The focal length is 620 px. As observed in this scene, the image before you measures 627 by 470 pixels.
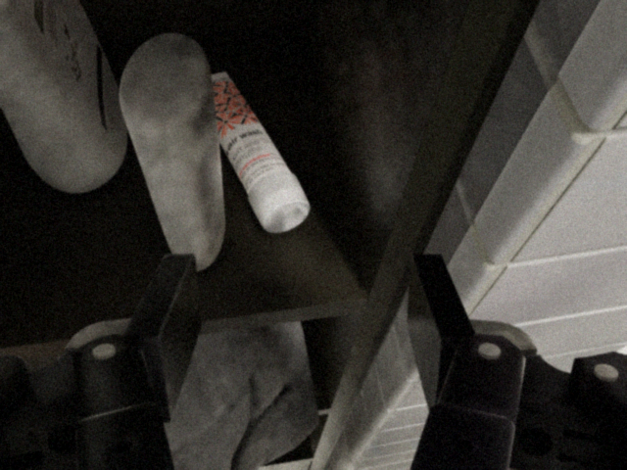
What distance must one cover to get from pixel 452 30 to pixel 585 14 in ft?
0.109

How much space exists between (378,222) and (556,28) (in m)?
0.129

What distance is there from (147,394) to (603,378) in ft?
0.244

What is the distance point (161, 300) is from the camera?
0.427 feet

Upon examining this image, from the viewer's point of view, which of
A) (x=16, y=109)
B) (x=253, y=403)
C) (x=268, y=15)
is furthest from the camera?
(x=253, y=403)

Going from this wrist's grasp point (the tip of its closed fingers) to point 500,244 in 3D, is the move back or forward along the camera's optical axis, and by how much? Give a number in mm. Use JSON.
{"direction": "forward", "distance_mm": 45}

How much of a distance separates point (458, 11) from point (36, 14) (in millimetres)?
180

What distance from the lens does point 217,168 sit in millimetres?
262

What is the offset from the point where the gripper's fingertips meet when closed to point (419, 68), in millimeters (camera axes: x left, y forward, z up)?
(-36, 33, 65)

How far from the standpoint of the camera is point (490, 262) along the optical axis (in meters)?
0.217

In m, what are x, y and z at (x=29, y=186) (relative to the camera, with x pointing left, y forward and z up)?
(0.153, 0.333, 0.026)

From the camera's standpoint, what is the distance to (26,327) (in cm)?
29.5

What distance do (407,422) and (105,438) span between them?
0.406m

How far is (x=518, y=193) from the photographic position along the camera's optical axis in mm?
186

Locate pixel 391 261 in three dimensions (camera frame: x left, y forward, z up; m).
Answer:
(-0.035, 0.277, -0.012)

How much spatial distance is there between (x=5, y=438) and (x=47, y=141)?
19.6 centimetres

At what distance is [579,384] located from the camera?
0.336ft

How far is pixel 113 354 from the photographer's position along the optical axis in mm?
108

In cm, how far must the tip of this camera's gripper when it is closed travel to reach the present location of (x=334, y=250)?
16.6

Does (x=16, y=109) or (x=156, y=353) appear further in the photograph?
(x=16, y=109)

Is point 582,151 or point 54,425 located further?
point 582,151

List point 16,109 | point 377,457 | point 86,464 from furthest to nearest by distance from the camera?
point 377,457, point 16,109, point 86,464

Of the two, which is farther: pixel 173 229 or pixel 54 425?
pixel 173 229

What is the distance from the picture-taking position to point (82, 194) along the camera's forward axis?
0.332 meters

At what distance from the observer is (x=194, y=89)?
0.214 metres

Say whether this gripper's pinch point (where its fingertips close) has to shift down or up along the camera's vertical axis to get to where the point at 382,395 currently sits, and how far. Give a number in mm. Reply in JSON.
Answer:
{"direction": "down", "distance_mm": 95}

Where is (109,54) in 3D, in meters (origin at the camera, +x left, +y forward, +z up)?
(0.126, 0.381, 0.111)
